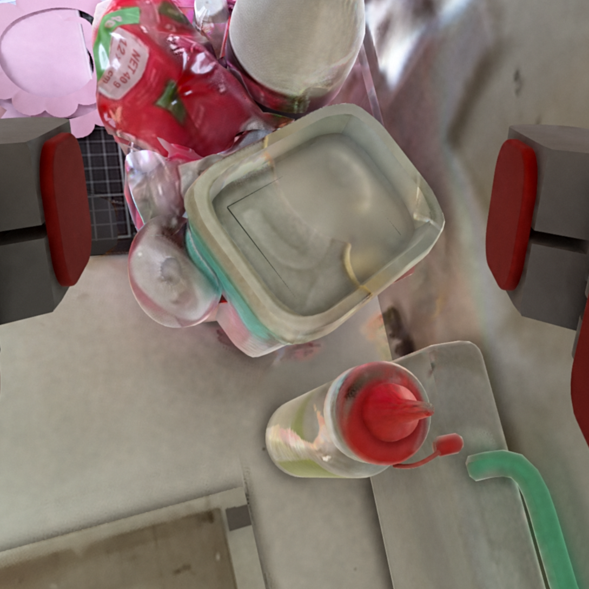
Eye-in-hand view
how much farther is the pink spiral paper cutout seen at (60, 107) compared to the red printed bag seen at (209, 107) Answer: Approximately 90 mm
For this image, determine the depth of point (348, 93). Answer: Approximately 385 mm
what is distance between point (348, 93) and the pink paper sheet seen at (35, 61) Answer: Approximately 218 mm
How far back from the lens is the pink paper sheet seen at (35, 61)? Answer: Approximately 390 mm
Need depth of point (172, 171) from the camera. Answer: Approximately 285 mm
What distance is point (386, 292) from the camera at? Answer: Approximately 402 mm
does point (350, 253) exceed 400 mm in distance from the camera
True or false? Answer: False
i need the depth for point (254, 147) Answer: Approximately 266 mm
